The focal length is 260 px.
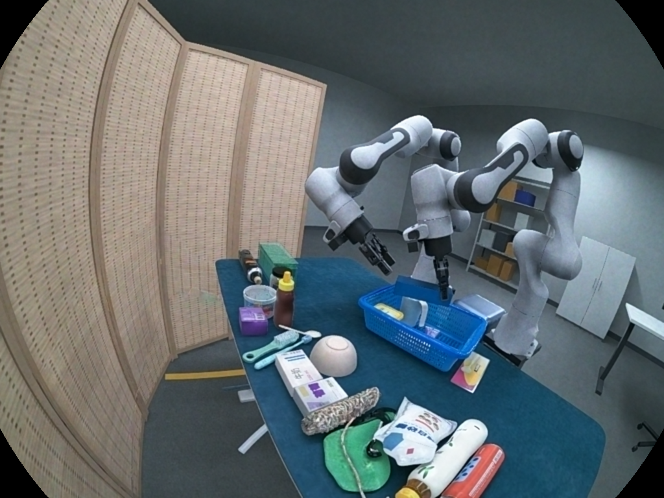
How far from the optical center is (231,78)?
3.544 feet

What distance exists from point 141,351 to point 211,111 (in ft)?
3.971

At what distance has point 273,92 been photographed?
50.22 inches

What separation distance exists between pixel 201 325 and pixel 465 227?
5.002ft

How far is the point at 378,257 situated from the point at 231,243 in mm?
1060

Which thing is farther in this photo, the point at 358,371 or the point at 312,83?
the point at 312,83

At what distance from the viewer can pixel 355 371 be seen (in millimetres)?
575

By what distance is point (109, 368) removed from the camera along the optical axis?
23.95 inches

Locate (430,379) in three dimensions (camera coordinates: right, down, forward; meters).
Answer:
(0.248, 0.329, 0.567)

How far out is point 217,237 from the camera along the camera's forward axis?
1355 millimetres

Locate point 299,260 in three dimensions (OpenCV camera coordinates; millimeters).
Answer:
(-156, 55, 1253)

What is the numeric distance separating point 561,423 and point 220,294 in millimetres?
1694

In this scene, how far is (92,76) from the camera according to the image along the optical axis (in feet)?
1.230

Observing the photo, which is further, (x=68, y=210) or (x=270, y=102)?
(x=270, y=102)

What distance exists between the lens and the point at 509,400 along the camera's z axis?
0.481 m

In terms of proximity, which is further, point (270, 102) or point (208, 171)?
point (270, 102)

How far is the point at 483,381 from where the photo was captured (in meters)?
0.558
